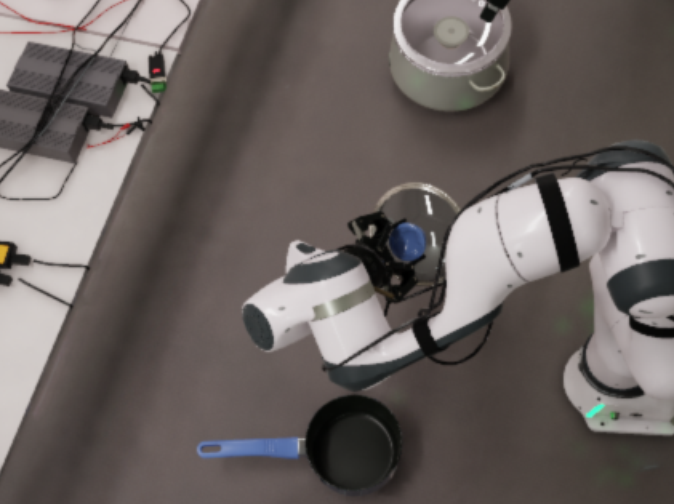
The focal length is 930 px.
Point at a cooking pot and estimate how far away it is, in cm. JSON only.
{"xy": [441, 85], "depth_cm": 188.1}
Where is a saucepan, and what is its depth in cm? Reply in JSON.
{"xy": [353, 461], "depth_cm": 166.5}
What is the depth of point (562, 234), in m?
1.030
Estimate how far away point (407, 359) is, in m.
1.175
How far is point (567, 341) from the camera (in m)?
1.753
